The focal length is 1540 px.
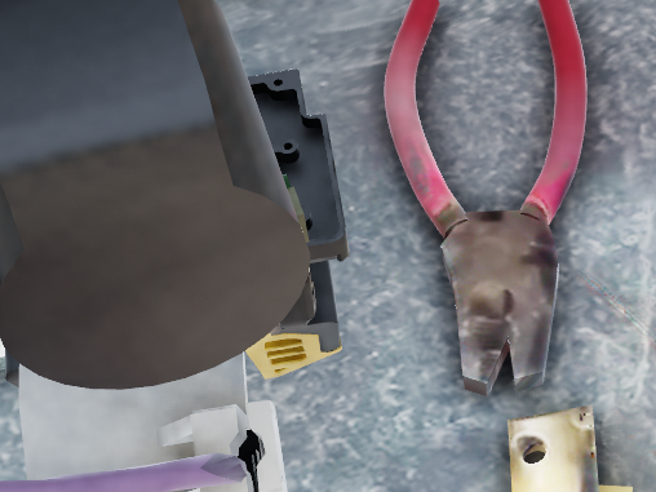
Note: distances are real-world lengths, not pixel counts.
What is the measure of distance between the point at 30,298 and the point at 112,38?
0.156ft

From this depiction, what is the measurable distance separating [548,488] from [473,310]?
7.0 centimetres

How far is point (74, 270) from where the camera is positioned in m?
0.260

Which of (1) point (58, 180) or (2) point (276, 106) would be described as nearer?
(1) point (58, 180)

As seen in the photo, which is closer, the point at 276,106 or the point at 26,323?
the point at 26,323

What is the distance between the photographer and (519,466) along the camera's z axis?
19.25 inches

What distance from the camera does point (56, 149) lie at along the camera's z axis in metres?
0.240

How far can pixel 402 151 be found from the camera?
568 millimetres

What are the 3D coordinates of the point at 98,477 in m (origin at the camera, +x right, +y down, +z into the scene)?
(-0.044, 0.044, 0.293)

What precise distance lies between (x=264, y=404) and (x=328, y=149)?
8.7 centimetres

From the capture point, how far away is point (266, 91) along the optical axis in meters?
0.410

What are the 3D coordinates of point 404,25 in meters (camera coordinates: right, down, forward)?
(0.030, -0.087, 0.603)

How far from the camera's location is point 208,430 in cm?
32.8

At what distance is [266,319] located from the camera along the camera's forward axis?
287mm

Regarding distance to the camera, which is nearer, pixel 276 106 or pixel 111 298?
pixel 111 298

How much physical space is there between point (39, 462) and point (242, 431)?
51mm

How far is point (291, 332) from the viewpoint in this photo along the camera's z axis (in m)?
0.409

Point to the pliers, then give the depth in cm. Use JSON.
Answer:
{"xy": [513, 304], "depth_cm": 52.4}
